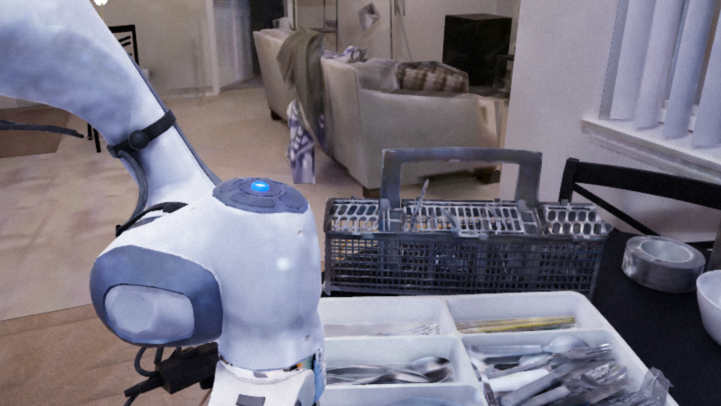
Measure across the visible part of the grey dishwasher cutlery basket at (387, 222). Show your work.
Real size ≈ 46.7 cm
Opposite edges: (324, 218), (604, 226)
Size in pixels = √((604 − 324)² + (226 − 218)²) = 280 px
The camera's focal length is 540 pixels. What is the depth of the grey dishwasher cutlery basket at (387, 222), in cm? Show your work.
Distance from the camera = focal length × real size / size in pixels = 540 × 46.7 / 280 = 90.1 cm
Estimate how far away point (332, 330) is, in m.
0.832
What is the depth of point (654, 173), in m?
1.147
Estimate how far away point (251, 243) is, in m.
0.377
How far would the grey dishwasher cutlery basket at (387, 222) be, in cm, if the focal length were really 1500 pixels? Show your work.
Distance from the camera = focal length × real size / size in pixels = 1500 × 46.7 / 280 = 250.2 cm
